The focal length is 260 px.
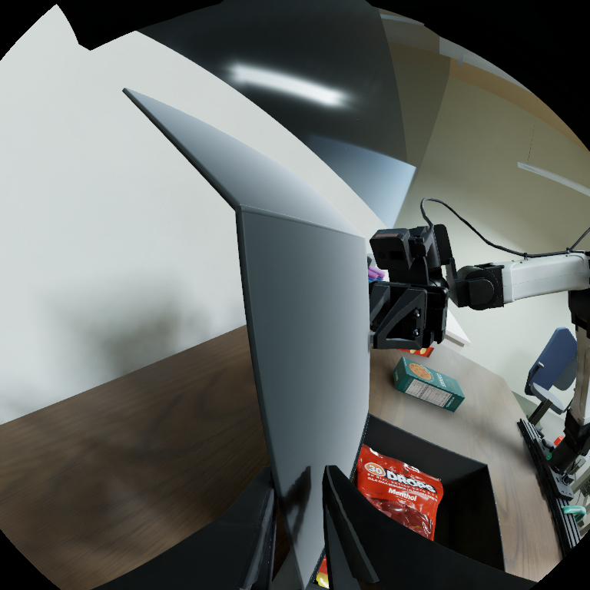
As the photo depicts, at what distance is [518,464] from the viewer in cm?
30.9

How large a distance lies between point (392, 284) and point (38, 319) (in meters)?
0.412

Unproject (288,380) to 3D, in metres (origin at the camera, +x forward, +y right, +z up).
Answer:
(0.065, -0.002, -0.022)

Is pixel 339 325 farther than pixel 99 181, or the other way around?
pixel 99 181

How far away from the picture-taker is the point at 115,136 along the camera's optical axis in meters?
0.187

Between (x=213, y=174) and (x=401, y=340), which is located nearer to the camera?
(x=213, y=174)

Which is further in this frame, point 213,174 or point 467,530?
point 467,530

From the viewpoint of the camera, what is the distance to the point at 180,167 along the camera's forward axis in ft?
0.930

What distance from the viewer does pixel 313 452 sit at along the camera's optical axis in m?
0.084

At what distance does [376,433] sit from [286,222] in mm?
273

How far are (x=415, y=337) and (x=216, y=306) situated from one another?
383mm

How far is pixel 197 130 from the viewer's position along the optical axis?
0.074 m

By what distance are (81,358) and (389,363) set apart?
60.4 centimetres

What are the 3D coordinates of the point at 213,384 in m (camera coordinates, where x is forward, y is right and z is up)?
(0.324, -0.110, -0.121)

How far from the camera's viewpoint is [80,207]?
7.59 inches

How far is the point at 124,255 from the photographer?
0.273 m

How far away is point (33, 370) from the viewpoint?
191 mm
